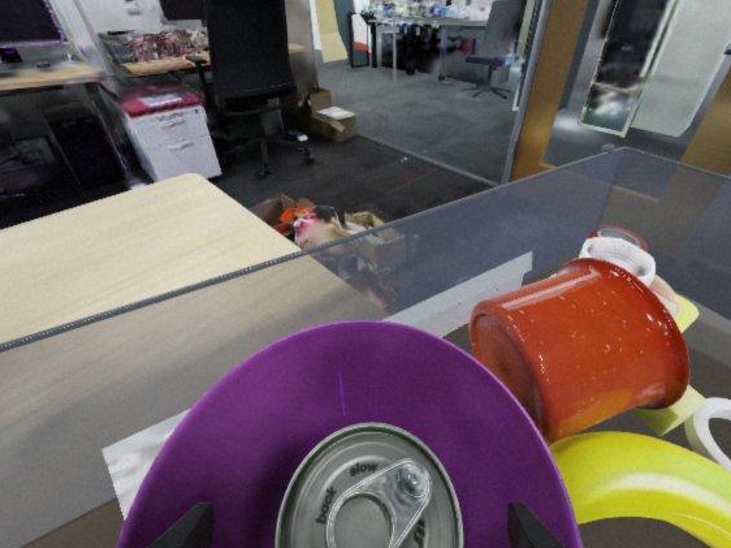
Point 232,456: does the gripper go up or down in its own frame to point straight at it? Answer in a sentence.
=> In gripper coordinates, the vertical direction toward point 232,456 is down.
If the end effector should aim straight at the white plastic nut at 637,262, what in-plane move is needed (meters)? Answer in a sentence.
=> The end effector points straight at the white plastic nut after shifting 0.232 m right and 0.029 m up.
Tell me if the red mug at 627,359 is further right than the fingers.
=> yes
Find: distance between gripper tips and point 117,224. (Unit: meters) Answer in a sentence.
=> Point 117,224 lies roughly 0.429 m from the fingertips.
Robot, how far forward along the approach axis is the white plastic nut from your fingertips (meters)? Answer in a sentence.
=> Moving straight along its axis, the tool tip reaches the level of the white plastic nut after 0.208 m.
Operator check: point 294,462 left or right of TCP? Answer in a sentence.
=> Point 294,462 is positioned to the gripper's left.
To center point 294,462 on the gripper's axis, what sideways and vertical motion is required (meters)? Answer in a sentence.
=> The in-plane displacement from the gripper axis to point 294,462 amounts to 0.041 m left and 0.050 m down.
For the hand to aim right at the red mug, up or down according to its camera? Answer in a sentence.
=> Judging by the wrist camera, the tool tip reaches alignment with the red mug by moving up.
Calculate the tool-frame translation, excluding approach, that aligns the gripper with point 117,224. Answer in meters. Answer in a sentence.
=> To center point 117,224 on the tool axis, the gripper moves 0.299 m left and 0.052 m up.
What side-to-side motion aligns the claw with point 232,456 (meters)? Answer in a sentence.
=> To be in line with point 232,456, the fingertips should slide 0.066 m left.
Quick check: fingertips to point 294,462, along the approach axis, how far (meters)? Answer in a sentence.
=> The approach depth from the fingertips to point 294,462 is about 0.077 m.
